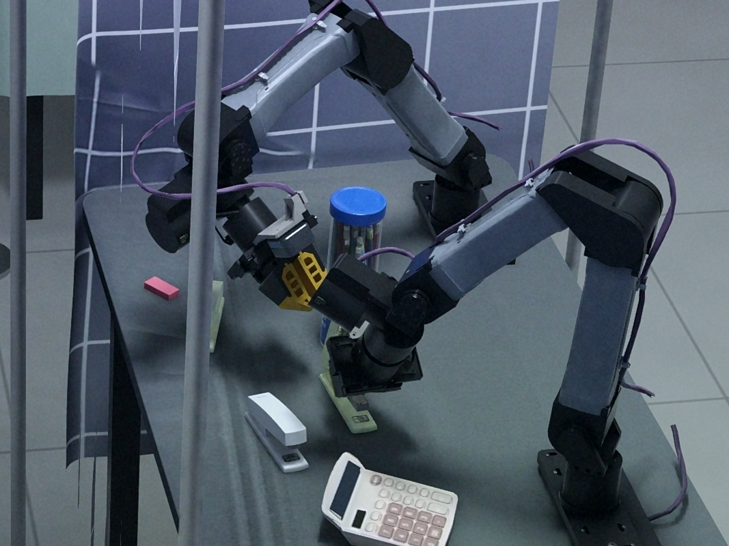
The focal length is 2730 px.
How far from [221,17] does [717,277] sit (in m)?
2.795

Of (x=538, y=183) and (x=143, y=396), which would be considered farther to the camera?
(x=143, y=396)

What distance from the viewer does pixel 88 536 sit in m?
4.195

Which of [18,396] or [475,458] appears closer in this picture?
[475,458]

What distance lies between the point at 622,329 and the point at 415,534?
32.8 centimetres

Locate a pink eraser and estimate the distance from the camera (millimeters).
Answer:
(157, 288), 3415 millimeters

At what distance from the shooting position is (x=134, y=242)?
11.557 feet

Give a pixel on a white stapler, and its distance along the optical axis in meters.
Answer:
(278, 422), 3.120 meters

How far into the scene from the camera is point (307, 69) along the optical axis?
3207mm

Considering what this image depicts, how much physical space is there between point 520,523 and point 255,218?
477 millimetres

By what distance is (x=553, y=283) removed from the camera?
3506 mm

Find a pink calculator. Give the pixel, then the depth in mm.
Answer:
[374,514], 3029 mm

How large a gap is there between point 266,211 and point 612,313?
1.611 ft

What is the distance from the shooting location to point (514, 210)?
289.9 cm

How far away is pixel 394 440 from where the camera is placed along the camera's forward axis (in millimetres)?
3188

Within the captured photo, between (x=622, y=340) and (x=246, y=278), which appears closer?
(x=622, y=340)

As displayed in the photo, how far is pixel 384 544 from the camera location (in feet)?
9.833

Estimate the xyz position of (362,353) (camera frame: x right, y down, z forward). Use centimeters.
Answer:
(-0.2, 9.1, 307.9)

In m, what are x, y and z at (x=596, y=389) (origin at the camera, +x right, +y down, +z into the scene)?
(0.252, 0.127, 2.969)

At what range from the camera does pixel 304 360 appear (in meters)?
3.318
